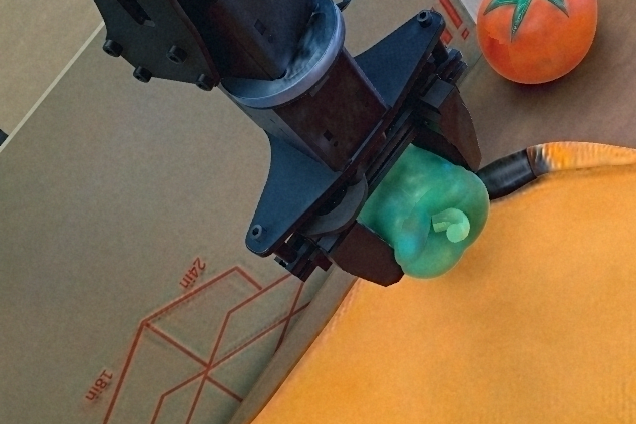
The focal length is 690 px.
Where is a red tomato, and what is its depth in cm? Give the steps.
Position in the image: (532, 14)
Opposite edges: (476, 25), (596, 25)
Apparent size = 596 - 476 = 120 px
True size: about 5.7 cm
Distance from the camera = focal length * true size / apparent size = 690 * 5.7 / 120 = 32.8 cm
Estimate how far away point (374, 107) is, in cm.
22.0
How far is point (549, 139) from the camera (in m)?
0.339
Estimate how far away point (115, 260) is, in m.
0.297
